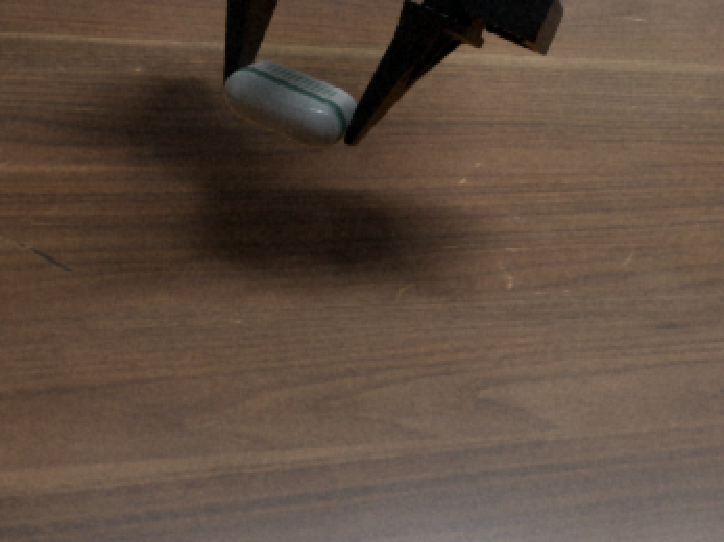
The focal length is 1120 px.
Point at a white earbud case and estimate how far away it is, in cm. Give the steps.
Location: (299, 109)
Opposite edges: (229, 77), (348, 128)
Size in pixels = sqrt((348 - 229)**2 + (128 - 77)**2) = 129 px
Actual size ~ 5.9 cm
Distance from the camera = focal length * actual size / size in pixels = 1120 * 5.9 / 129 = 51.2 cm
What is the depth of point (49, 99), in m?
0.580
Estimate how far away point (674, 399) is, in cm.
53.2
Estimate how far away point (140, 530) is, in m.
0.426
